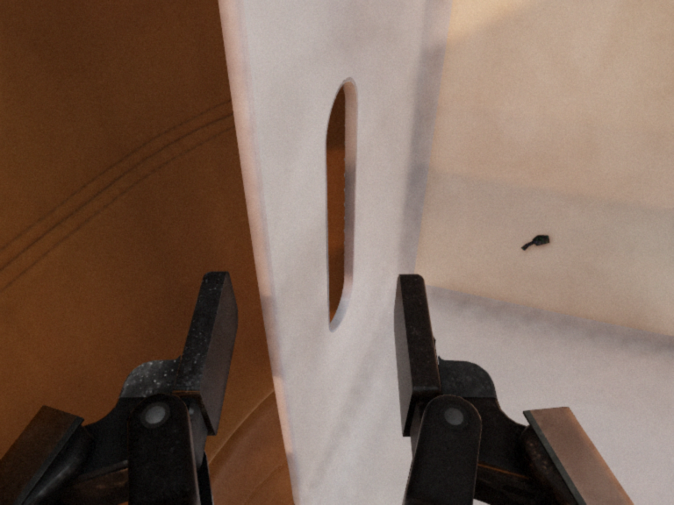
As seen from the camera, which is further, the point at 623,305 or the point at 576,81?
the point at 623,305

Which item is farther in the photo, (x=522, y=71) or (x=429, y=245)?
(x=429, y=245)

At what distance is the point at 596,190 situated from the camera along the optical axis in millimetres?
243

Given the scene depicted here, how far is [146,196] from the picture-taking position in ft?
0.608

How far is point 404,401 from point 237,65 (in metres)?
0.084

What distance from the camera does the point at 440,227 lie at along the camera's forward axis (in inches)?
11.23

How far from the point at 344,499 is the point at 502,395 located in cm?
10.4

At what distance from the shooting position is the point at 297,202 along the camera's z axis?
0.124 metres

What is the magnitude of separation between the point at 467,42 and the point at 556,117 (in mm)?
54

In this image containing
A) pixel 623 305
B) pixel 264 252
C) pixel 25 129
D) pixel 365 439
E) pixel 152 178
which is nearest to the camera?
pixel 264 252

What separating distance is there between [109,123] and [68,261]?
47mm

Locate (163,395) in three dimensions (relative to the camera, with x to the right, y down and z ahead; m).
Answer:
(-0.037, 0.030, 0.104)

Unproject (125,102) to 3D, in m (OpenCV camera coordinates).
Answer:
(-0.071, -0.050, 0.164)

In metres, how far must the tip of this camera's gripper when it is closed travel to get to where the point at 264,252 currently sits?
0.034

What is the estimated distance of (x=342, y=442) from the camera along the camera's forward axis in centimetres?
24.5

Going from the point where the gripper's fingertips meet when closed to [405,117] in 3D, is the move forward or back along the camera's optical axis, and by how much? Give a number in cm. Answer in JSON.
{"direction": "forward", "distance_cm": 7.4}

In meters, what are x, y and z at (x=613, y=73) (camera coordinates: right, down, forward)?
(0.116, -0.076, 0.207)

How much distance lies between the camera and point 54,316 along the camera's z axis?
16.0cm

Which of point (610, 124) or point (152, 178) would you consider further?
point (610, 124)

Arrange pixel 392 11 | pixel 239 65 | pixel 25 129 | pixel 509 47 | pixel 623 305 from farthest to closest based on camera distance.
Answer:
1. pixel 623 305
2. pixel 509 47
3. pixel 392 11
4. pixel 25 129
5. pixel 239 65

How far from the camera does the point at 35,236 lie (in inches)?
5.79

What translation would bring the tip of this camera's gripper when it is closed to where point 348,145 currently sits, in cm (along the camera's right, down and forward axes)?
(1.0, -4.7, 1.6)

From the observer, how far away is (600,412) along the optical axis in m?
0.265

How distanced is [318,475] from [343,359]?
0.056 meters

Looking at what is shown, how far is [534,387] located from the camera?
0.277m

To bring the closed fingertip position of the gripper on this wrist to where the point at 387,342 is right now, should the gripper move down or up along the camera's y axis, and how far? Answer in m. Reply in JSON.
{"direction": "down", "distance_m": 0.041}

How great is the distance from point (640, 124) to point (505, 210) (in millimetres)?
73
